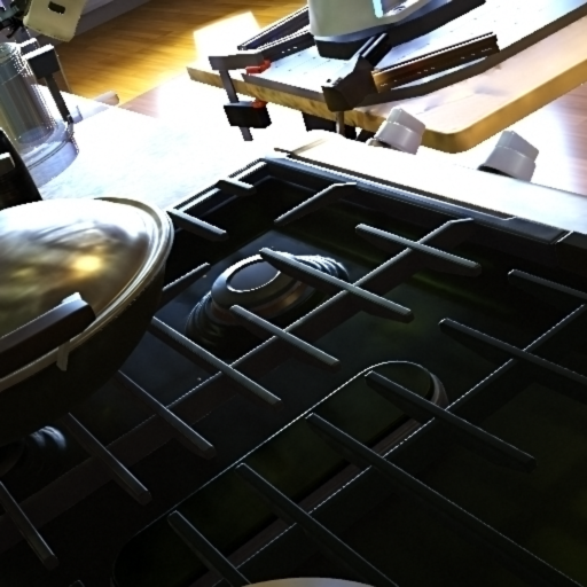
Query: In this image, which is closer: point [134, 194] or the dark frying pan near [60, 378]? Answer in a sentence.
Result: Between point [134, 194] and the dark frying pan near [60, 378], the lens is nearest to the dark frying pan near [60, 378].
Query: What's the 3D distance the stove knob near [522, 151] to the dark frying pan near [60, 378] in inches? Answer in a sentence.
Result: The Euclidean distance from the stove knob near [522, 151] to the dark frying pan near [60, 378] measures 16.6 inches.
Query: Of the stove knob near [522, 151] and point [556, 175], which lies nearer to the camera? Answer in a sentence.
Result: Of the stove knob near [522, 151] and point [556, 175], the camera is closer to the stove knob near [522, 151].
